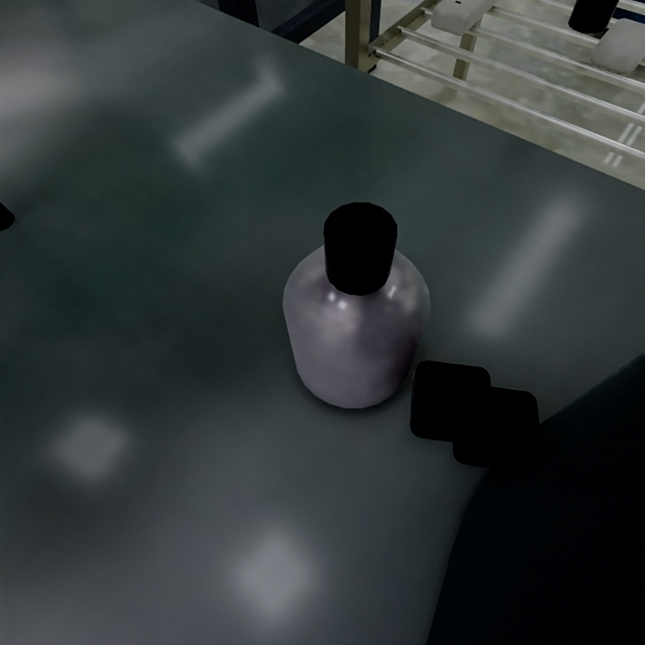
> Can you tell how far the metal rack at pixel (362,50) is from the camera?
58.8 centimeters.
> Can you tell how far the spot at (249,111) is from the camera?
46.6 centimeters.
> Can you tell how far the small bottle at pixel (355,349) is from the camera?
21.9 centimeters.
